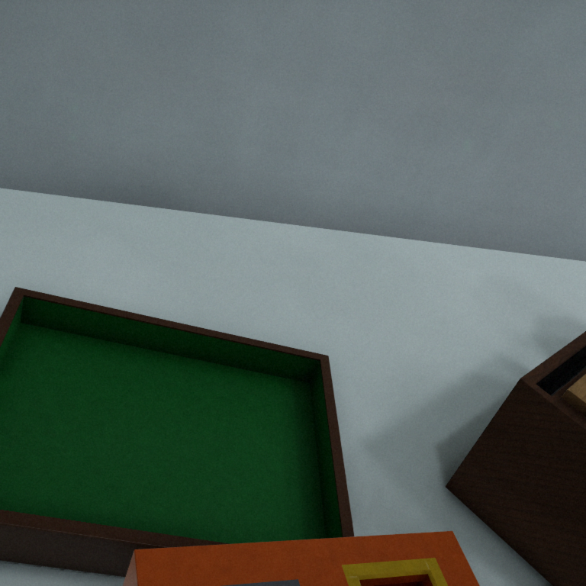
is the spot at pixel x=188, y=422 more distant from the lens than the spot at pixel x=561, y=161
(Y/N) N
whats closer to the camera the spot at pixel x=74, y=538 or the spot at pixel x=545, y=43 The spot at pixel x=74, y=538
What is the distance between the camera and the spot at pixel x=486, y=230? 64.0 cm
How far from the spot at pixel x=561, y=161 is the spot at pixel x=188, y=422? 43.8 cm
